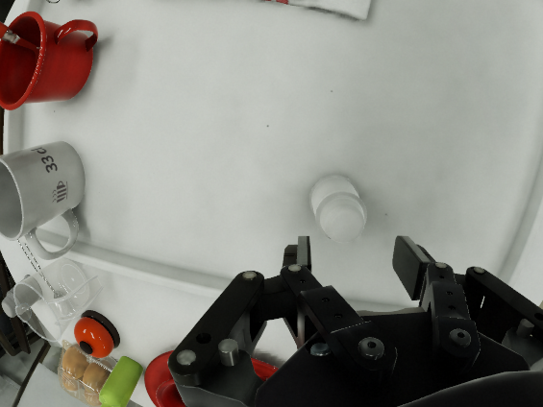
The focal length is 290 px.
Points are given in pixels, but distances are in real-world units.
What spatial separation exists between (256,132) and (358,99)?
95 millimetres

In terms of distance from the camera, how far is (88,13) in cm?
22.7

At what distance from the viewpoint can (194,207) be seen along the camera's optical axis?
0.276 m

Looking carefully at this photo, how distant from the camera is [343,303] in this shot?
8.5cm

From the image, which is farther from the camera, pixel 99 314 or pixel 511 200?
pixel 99 314

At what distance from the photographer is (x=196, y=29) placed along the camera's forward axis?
22.8cm

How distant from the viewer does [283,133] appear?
24.9 centimetres

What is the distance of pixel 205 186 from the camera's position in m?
0.269

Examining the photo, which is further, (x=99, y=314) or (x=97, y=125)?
(x=99, y=314)

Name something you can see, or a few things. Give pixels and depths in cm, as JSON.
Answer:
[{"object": "red mug", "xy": [67, 79], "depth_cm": 21.7}, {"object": "green bottle", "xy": [115, 398], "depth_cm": 28.6}, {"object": "white mug", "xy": [17, 178], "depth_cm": 18.5}, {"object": "small white bottle", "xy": [334, 197], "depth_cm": 20.8}, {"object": "clear measuring cup", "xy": [57, 300], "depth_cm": 23.6}]

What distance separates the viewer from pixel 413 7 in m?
0.203

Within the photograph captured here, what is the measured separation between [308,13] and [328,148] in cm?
12.5

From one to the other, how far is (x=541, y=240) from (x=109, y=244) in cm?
53.9

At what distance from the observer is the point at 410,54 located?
21.6 centimetres

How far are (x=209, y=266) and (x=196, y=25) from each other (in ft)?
0.782

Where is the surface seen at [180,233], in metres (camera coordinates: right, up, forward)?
(-0.094, -0.030, 0.286)

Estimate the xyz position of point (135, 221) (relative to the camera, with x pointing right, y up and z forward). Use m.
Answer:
(-0.146, -0.017, 0.287)

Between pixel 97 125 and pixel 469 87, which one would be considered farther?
pixel 97 125
